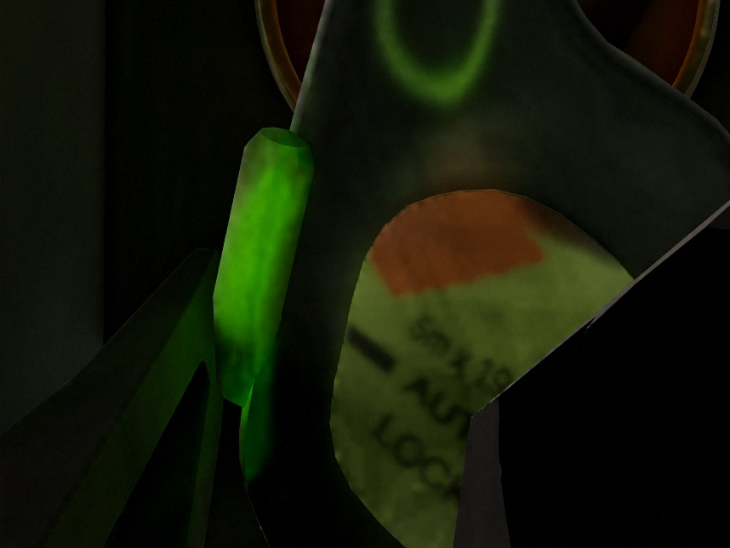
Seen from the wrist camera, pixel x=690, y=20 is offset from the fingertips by 3.1 cm right.
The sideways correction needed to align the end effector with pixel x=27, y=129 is 6.6 cm left.
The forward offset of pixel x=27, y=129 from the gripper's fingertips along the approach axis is 1.7 cm.
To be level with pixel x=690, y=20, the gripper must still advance 4.2 cm.
